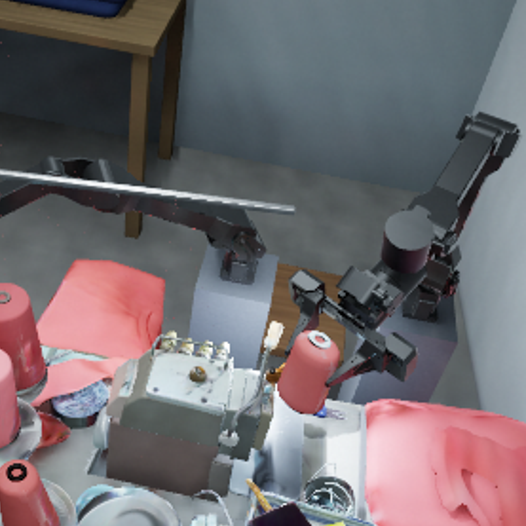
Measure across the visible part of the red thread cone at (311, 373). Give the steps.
Physical size ≈ 5.8 cm
Endpoints: (285, 364), (328, 379)
Size in the image = sqrt((328 - 285)^2 + (379 - 364)^2) = 46 px
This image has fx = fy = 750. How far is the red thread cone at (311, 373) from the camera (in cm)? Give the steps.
Depth = focal length * physical size / size in the image = 750 * 5.8 / 46 = 94.6 cm
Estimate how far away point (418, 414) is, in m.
1.304
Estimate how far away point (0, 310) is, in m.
0.988
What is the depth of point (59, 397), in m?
1.263
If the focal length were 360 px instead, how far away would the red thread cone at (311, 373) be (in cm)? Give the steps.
Depth = focal length * physical size / size in the image = 360 * 5.8 / 46 = 45.4 cm
